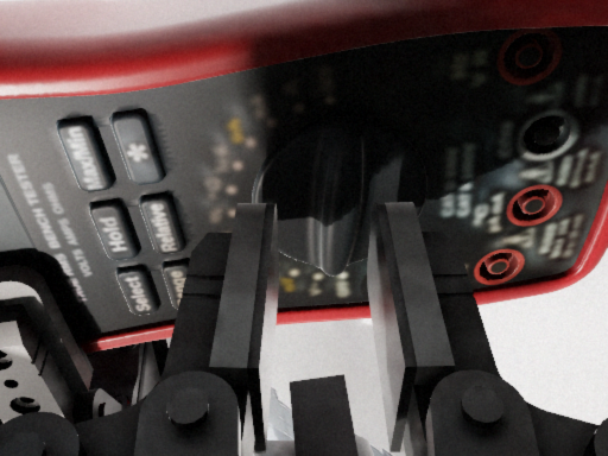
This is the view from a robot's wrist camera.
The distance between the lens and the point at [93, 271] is 13.5 centimetres.
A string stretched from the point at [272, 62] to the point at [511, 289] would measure 8.2 centimetres.
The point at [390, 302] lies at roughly 9.3 centimetres from the camera.
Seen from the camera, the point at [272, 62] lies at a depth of 10.7 centimetres.
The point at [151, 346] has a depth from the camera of 21.1 centimetres.
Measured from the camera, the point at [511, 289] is 14.8 centimetres away.
